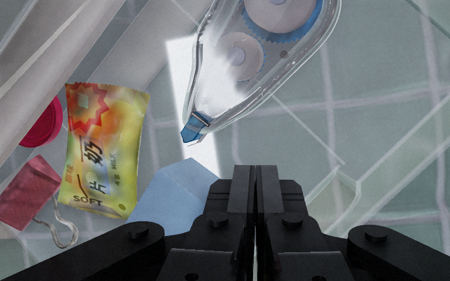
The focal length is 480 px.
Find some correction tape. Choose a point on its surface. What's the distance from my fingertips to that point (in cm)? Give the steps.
Where the fingertips would meet: at (255, 201), depth ≈ 15.3 cm
Correction tape: at (224, 74), depth ≈ 18.2 cm
Ahead = object depth - fingertip depth = 18.2 - 15.3 = 2.9 cm
Right of the fingertips ≈ -1.0 cm
Down from the fingertips ≈ -4.4 cm
Total distance = √(ahead² + right² + down²) = √(2.9² + (-1.0)² + (-4.4)²) = 5.4 cm
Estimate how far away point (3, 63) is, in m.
0.15
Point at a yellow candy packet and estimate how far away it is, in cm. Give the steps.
Pixel: (107, 166)
Edges: (92, 213), (108, 85)
Span in pixels = √((108 - 92)² + (213 - 85)²) = 129 px
Physical span ≈ 5.8 cm
Depth = focal length × physical span / span in pixels = 480 × 5.8 / 129 = 21.6 cm
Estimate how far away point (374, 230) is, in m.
0.11
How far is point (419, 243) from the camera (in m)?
0.10
